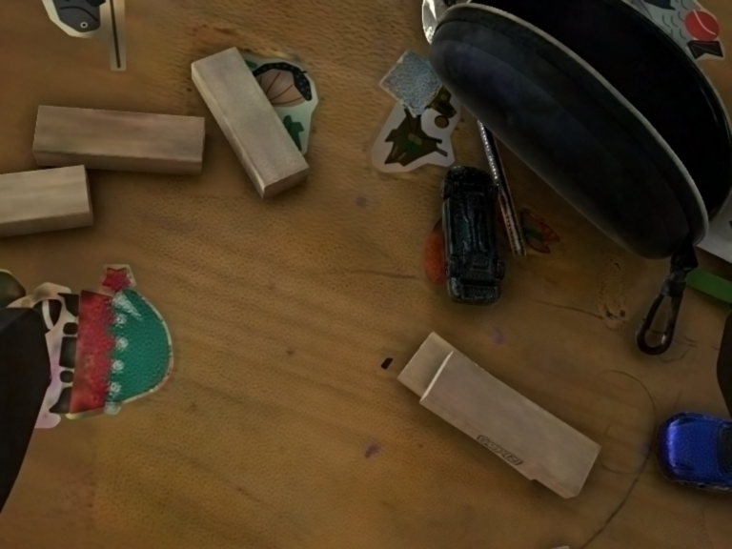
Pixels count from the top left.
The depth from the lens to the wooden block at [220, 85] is 40.8 centimeters.
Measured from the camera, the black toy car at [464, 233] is 39.5 centimeters away.
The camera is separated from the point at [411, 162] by 42.6 centimeters.
